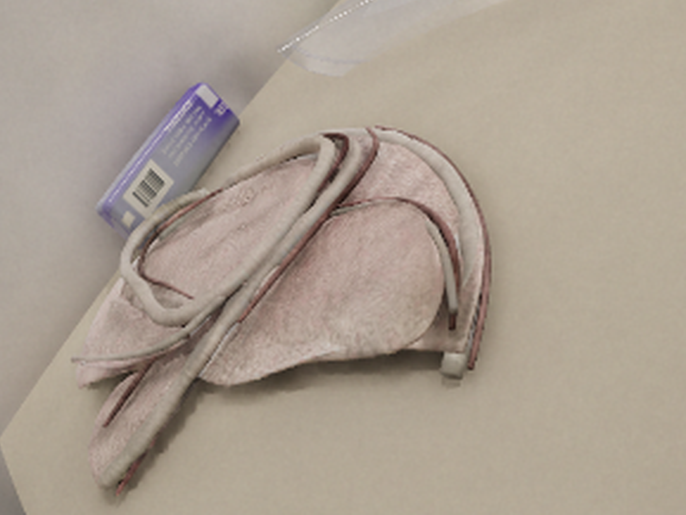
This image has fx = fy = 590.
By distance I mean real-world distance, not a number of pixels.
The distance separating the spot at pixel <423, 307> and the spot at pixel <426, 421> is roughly 0.034 metres.
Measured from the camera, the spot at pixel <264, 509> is 0.174 metres away.
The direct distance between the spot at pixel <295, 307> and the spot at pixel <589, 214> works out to 0.106 metres.
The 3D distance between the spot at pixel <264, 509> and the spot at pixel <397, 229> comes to 0.102 metres.
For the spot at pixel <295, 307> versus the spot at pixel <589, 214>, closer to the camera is the spot at pixel <589, 214>.
